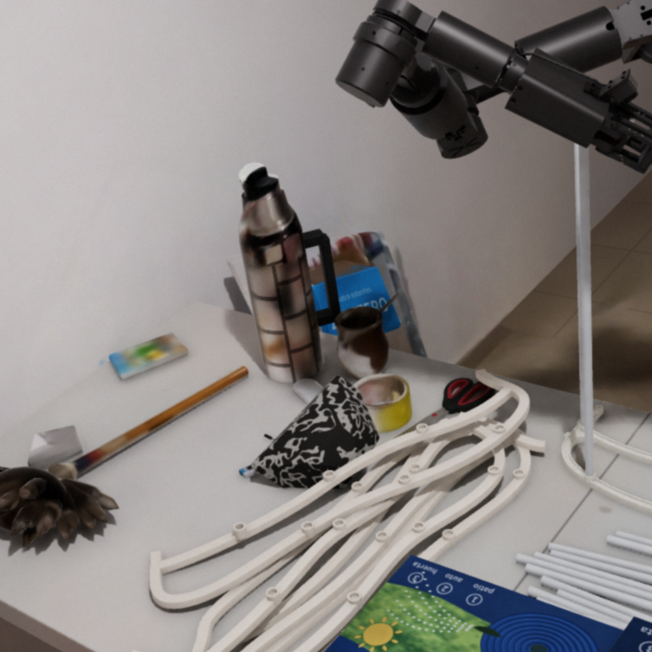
1. Please determine how far apart the thermos near column 293, row 337 and the spot at pixel column 240, row 419 are. Report lengths in cm.
Around 16 centimetres.
2. Find the distance between the spot at pixel column 154, row 577 and the camera. Report lengths in cm.
The depth is 134 centimetres.
3. what is distance of the thermos near column 293, row 337 to the camera
Report lengths in cm.
Estimated at 168 centimetres.
4. Has the spot at pixel column 425, row 473 got more than 68 centimetres of space between it and the camera? (Y/N)
Y
5. please estimate depth for the spot at pixel column 33, row 603
Report lengths in cm.
Maybe 135 centimetres.
6. At what distance from the camera does the spot at pixel column 54, row 399 appear? Report lengths in cm.
179 centimetres.
7. Less than 59 centimetres between the lens and the spot at pixel column 316, row 471? (Y/N)
N
8. Please tell me the depth of the spot at pixel column 240, row 419 as seen from the camera. Report lengths in cm.
166 centimetres or so.
